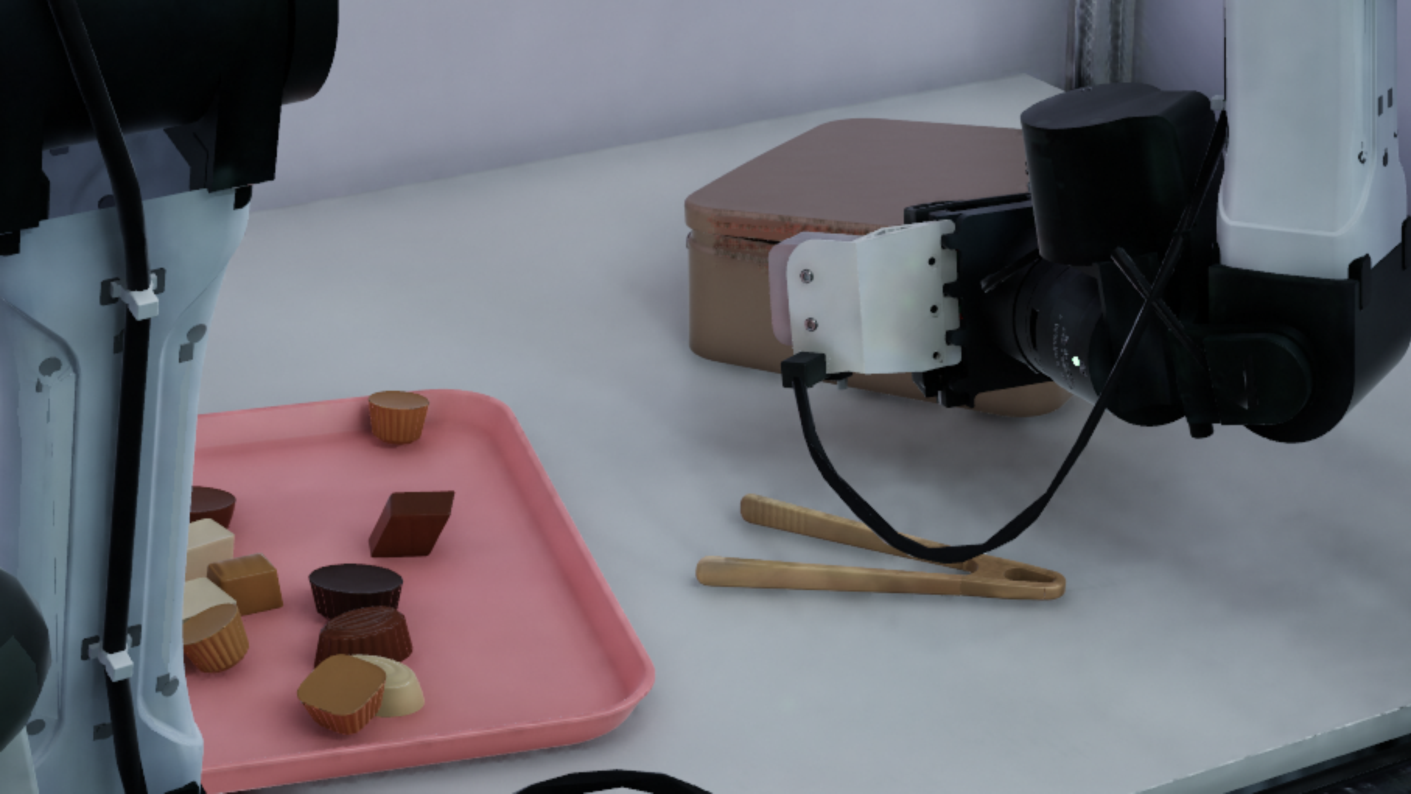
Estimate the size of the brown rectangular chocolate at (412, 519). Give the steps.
Real size ≈ 2.6 cm
Endpoints: (412, 491), (412, 556)
Apparent size = 556 − 491 = 65 px
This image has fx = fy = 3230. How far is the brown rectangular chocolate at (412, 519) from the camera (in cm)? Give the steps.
Depth = focal length × real size / apparent size = 3230 × 2.6 / 65 = 129.2 cm
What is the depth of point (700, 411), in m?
1.43
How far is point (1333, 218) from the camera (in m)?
1.15
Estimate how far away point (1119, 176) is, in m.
1.19
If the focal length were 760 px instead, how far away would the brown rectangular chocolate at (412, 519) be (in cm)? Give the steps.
Depth = focal length × real size / apparent size = 760 × 2.6 / 65 = 30.4 cm
